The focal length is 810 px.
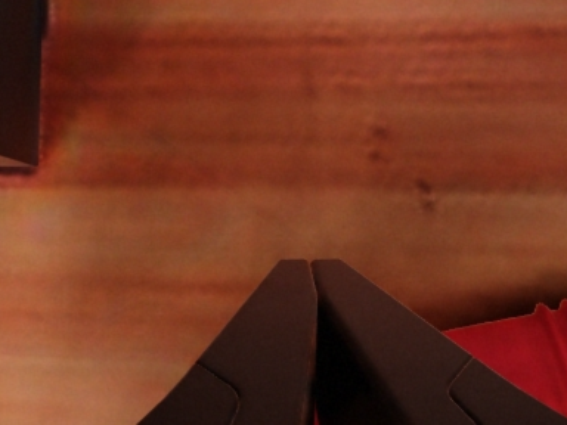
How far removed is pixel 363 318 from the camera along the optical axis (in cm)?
8.6

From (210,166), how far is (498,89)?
5.2 cm

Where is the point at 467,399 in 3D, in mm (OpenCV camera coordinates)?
(16, 16, 69)

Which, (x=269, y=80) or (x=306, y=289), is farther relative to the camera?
(x=269, y=80)

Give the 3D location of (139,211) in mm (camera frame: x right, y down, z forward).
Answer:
(-26, 0, 148)

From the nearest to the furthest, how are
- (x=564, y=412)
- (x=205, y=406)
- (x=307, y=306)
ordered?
(x=205, y=406) < (x=307, y=306) < (x=564, y=412)

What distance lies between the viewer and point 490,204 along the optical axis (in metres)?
0.139

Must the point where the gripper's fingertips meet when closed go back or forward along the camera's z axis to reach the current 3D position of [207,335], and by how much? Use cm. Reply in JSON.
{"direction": "forward", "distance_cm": 3.3}

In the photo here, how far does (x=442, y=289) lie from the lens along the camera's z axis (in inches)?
5.49

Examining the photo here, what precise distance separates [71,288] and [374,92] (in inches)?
2.57

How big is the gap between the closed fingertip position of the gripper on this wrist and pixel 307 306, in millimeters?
22

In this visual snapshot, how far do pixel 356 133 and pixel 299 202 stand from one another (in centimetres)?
1.6

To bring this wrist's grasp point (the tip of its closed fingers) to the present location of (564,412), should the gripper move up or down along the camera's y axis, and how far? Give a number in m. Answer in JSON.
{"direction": "down", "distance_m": 0.020}

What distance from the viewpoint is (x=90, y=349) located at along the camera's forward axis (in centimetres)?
14.7

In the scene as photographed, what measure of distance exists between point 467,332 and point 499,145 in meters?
0.033

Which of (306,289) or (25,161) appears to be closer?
(306,289)

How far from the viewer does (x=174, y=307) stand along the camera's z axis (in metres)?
0.146

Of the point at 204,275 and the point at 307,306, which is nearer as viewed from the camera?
the point at 307,306

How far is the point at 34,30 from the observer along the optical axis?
5.86 inches

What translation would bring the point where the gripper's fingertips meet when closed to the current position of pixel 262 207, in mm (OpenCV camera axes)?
(-7, -12, 33)

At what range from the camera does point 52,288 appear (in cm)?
14.9

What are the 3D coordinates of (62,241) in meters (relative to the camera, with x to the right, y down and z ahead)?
(-0.041, 0.005, 0.149)

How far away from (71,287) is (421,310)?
0.207 ft

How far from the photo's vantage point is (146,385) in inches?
5.72

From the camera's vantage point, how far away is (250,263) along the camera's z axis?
0.144m

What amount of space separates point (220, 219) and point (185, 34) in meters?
0.035

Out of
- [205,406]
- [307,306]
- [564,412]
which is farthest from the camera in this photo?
[564,412]
